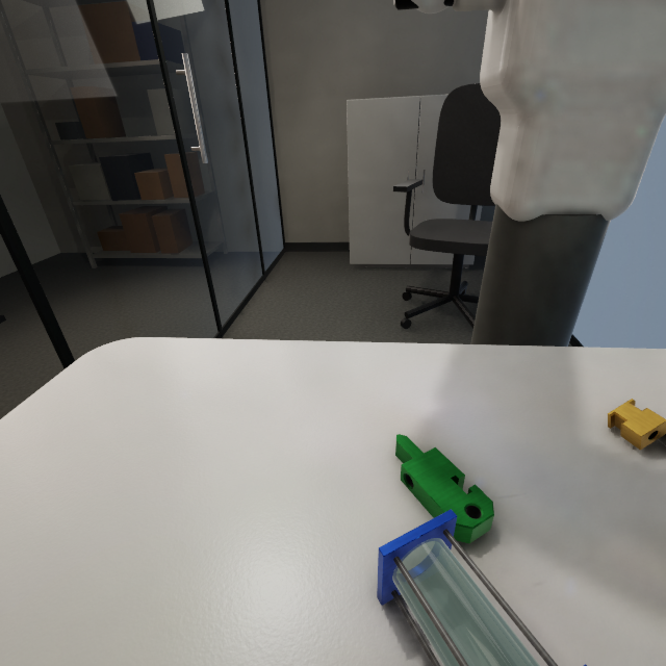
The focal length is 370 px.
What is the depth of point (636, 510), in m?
0.246
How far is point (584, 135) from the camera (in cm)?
49.2
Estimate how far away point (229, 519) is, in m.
0.252
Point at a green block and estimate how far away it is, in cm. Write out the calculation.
Pixel: (440, 479)
Edge pixels: (422, 504), (457, 467)
Size in the image = √((457 - 422)² + (504 - 467)²) = 51 px
Real size ≈ 3.6 cm
Distance from the camera = focal length × real size / size in the image = 370 × 3.6 / 51 = 26.1 cm
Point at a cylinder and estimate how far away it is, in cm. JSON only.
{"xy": [466, 639], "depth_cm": 15.7}
